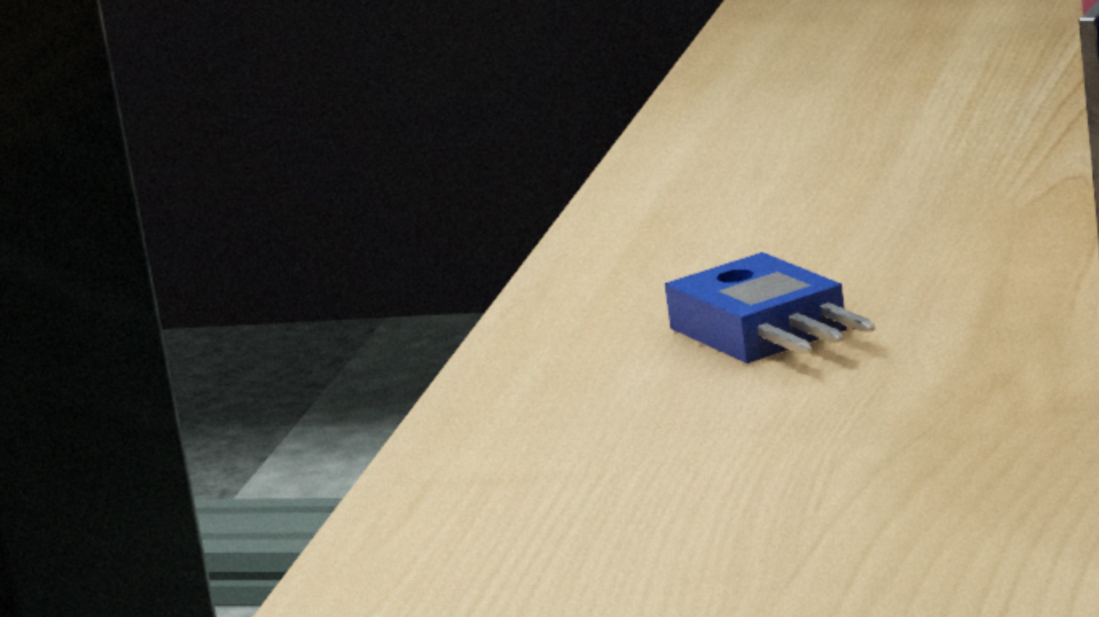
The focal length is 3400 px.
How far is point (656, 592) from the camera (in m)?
0.623
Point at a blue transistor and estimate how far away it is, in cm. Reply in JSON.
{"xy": [704, 304], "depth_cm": 73.4}
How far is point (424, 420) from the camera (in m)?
0.722
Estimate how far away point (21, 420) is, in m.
0.929
